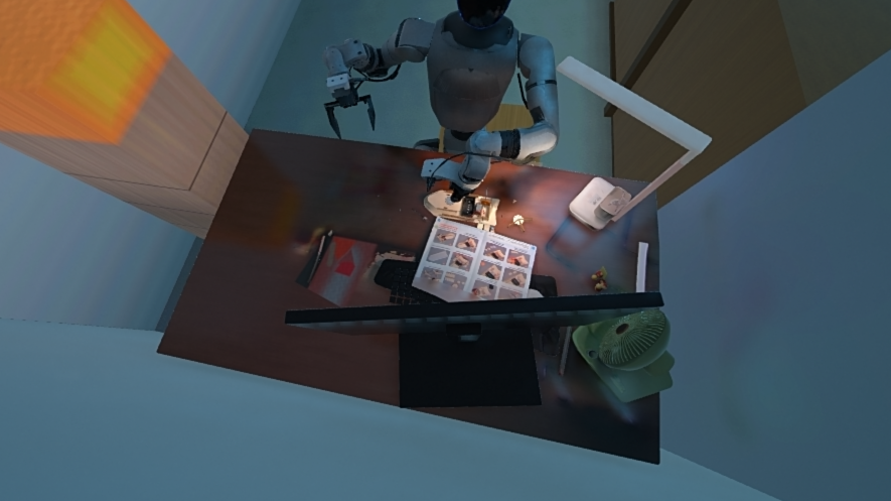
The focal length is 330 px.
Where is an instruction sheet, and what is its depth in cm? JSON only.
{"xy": [473, 265], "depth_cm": 85.2}
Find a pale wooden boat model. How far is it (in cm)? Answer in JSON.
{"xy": [484, 208], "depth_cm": 93.6}
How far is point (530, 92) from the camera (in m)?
0.730
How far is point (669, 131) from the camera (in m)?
0.603
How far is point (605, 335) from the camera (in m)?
0.765
